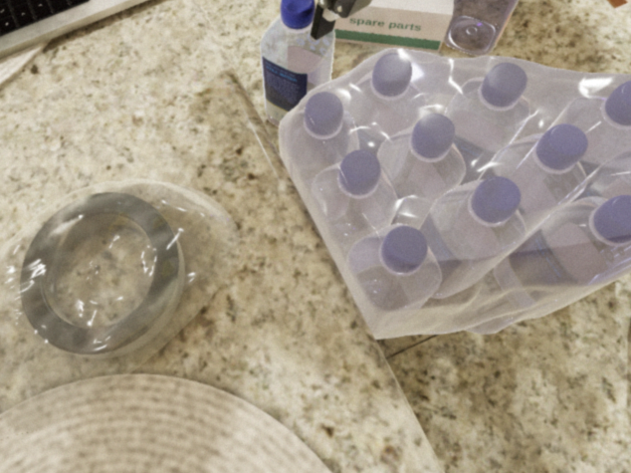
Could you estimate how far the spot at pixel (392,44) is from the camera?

66.1 centimeters.

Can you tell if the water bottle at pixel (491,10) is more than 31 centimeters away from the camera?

Yes.

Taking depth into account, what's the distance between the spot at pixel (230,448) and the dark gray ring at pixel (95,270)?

16.1 centimeters.

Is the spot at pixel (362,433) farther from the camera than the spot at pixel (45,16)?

No.

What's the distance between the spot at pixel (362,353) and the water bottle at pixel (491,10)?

38.7 centimeters.

